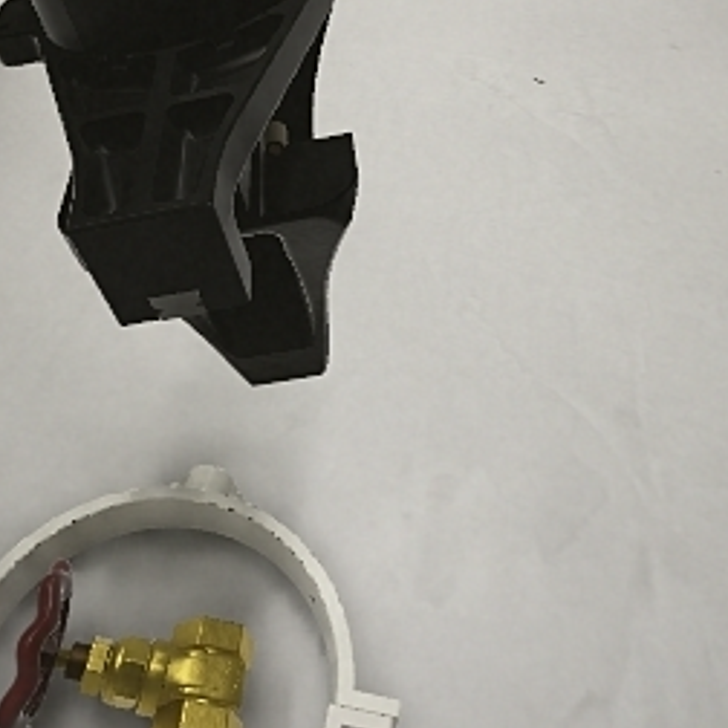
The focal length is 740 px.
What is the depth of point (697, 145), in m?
0.477
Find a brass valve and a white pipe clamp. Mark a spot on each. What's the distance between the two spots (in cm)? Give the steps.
Brass valve: pixel (215, 654), depth: about 21.6 cm
White pipe clamp: pixel (4, 585), depth: about 23.2 cm
Difference across the image: about 7.0 cm
Depth difference = 23.2 - 21.6 = 1.6 cm
Distance = sqrt(difference across the image^2 + depth difference^2) = sqrt(7.0^2 + 1.6^2) = 7.2 cm
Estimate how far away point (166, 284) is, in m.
0.103
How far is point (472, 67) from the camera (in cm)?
53.2
